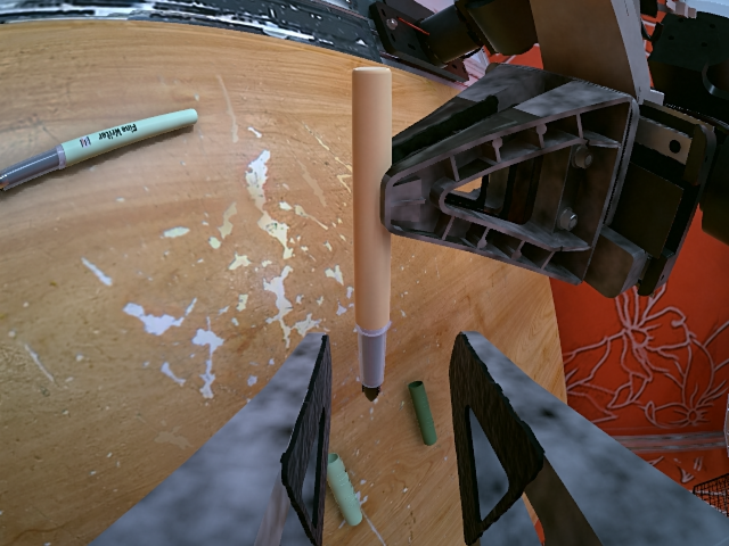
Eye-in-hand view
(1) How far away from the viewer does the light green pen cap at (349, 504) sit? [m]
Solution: 0.216m.
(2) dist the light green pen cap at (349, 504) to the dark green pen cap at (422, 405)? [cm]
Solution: 10.1cm.
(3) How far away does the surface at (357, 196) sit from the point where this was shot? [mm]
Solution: 96mm.
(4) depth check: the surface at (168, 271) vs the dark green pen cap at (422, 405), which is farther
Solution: The dark green pen cap at (422, 405).
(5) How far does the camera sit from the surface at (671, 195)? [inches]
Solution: 3.4in.
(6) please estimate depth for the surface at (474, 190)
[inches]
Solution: 5.7in.
